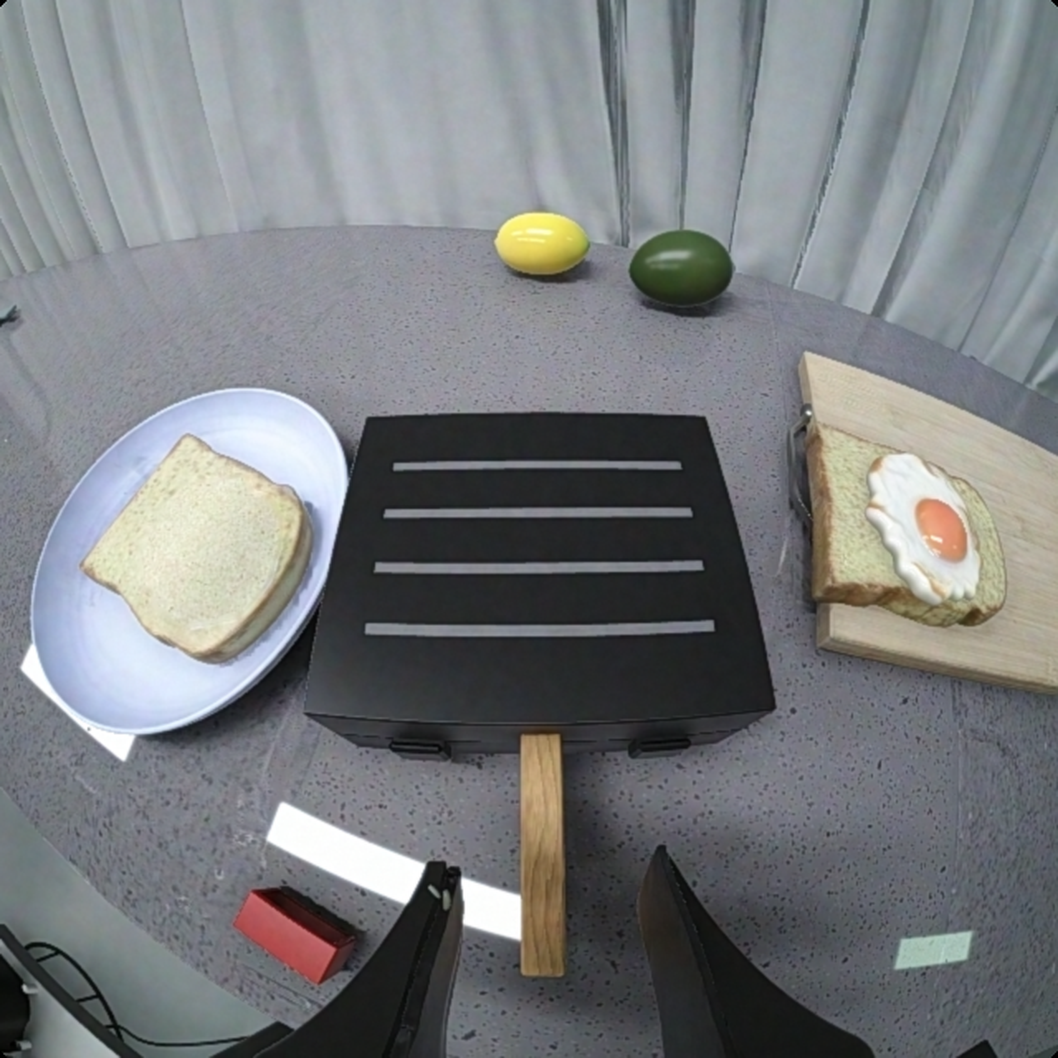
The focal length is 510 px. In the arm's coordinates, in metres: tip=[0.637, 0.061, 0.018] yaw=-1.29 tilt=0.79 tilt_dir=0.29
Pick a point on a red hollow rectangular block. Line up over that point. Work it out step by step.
Red hollow rectangular block: pixel (293, 931)
Spot straight below the gripper: (545, 872)
Error right in the image: about -0.093 m
Error up in the image: about -0.035 m
Image right, in the arm's axes = (cos(yaw), sin(yaw)) = (cos(-1.29), sin(-1.29)) = (0.277, -0.961)
Image up, in the arm's axes = (-sin(yaw), cos(yaw)) = (0.961, 0.277)
Move = error right * image right + error up * image up = -0.093 * (0.277, -0.961) + (-0.035) * (0.961, 0.277) = (-0.059, 0.080) m
Target = tip + move = (0.637, 0.061) + (-0.059, 0.080) = (0.578, 0.141) m
Distance to move = sqrt((-0.059)^2 + 0.080^2) = 0.099 m
Lined up before the move (within 0.02 m)? 0.099 >= 0.02, so no
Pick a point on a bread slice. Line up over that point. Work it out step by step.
Bread slice: pixel (182, 567)
Spot straight below the gripper: (545, 872)
Error right in the image: about -0.184 m
Error up in the image: about 0.120 m
Image right, in the arm's axes = (cos(yaw), sin(yaw)) = (cos(-1.29), sin(-1.29)) = (0.277, -0.961)
Image up, in the arm's axes = (-sin(yaw), cos(yaw)) = (0.961, 0.277)
Move = error right * image right + error up * image up = -0.184 * (0.277, -0.961) + 0.120 * (0.961, 0.277) = (0.064, 0.210) m
Target = tip + move = (0.637, 0.061) + (0.064, 0.210) = (0.701, 0.271) m
Distance to move = sqrt(0.064^2 + 0.210^2) = 0.220 m
Lined up before the move (within 0.02 m)? 0.220 >= 0.02, so no
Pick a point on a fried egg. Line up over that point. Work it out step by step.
Fried egg: pixel (926, 536)
Spot straight below the gripper: (545, 872)
Error right in the image: about 0.198 m
Error up in the image: about 0.127 m
Image right, in the arm's axes = (cos(yaw), sin(yaw)) = (cos(-1.29), sin(-1.29)) = (0.277, -0.961)
Image up, in the arm's axes = (-sin(yaw), cos(yaw)) = (0.961, 0.277)
Move = error right * image right + error up * image up = 0.198 * (0.277, -0.961) + 0.127 * (0.961, 0.277) = (0.177, -0.155) m
Target = tip + move = (0.637, 0.061) + (0.177, -0.155) = (0.814, -0.094) m
Distance to move = sqrt(0.177^2 + (-0.155)^2) = 0.235 m
Lined up before the move (within 0.02 m)? 0.235 >= 0.02, so no
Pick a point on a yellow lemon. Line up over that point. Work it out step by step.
Yellow lemon: pixel (516, 245)
Spot straight below the gripper: (545, 872)
Error right in the image: about -0.017 m
Error up in the image: about 0.416 m
Image right, in the arm's axes = (cos(yaw), sin(yaw)) = (cos(-1.29), sin(-1.29)) = (0.277, -0.961)
Image up, in the arm's axes = (-sin(yaw), cos(yaw)) = (0.961, 0.277)
Move = error right * image right + error up * image up = -0.017 * (0.277, -0.961) + 0.416 * (0.961, 0.277) = (0.395, 0.132) m
Target = tip + move = (0.637, 0.061) + (0.395, 0.132) = (1.032, 0.193) m
Distance to move = sqrt(0.395^2 + 0.132^2) = 0.416 m
Lined up before the move (within 0.02 m)? 0.416 >= 0.02, so no
